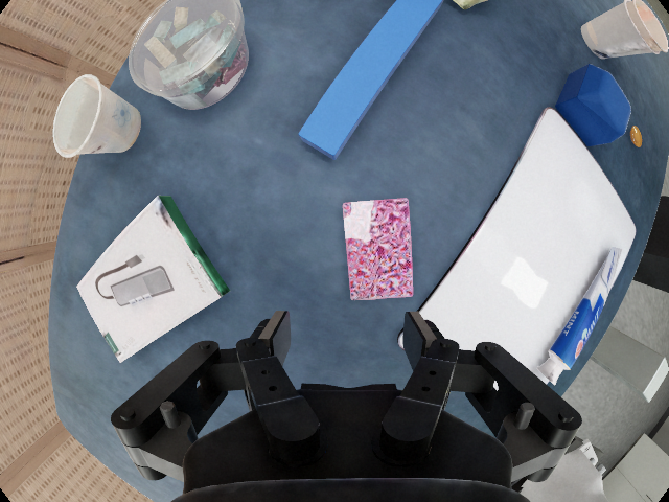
Is the camera closer to the point at <208, 413> than to the long blue block at <322, 134>? Answer: Yep
I want to know how far the white cup at <94, 113> is from the pink card at <390, 274>. Answer: 339mm
Work out how far the long blue block at <322, 134> is from the point at <515, 374>. Answer: 196mm
Please give distance of the point at <133, 275> from the point at <341, 120>. Answer: 240mm
Estimate, in the real 3D scene, the distance from the point at <208, 413> to the point at <585, 108>. Answer: 365mm
Is the pink card at <390, 274> in excess of 100mm from the lens? Answer: Yep
Which sits further from the lens, the point at <585, 108> or the point at <515, 374>? Answer: The point at <585, 108>
How far does the camera sit from the white cup at <94, 113>? Answer: 190mm
